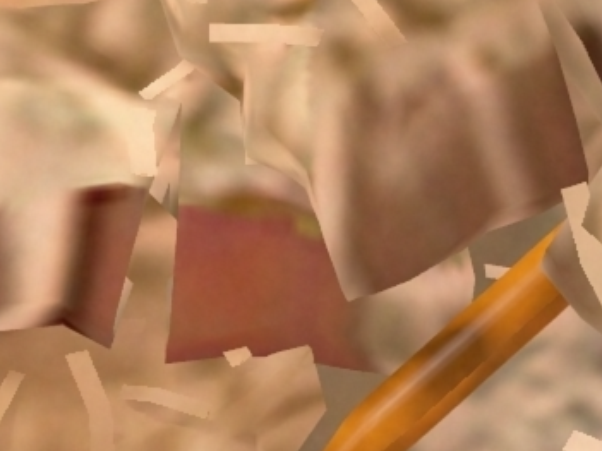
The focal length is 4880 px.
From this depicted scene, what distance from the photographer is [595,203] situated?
561 mm

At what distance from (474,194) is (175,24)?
43 millimetres

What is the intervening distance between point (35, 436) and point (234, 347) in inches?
1.00

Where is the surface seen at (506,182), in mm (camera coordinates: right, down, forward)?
(24, -5, 574)

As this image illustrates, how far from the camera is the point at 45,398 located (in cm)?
57.2

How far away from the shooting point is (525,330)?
1.856 ft

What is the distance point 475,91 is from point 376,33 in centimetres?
1.4

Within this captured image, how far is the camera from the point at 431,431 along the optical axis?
0.57m

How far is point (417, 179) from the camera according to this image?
57.1 centimetres

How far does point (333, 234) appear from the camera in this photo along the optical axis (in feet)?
1.88

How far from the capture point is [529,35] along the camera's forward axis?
0.57m

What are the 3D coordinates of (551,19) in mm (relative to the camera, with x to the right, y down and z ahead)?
(30, -25, 590)

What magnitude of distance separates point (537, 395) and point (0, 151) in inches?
2.74

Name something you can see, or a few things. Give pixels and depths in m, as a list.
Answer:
- orange-brown pencil (388, 408): 0.561 m

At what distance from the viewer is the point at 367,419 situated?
0.56m
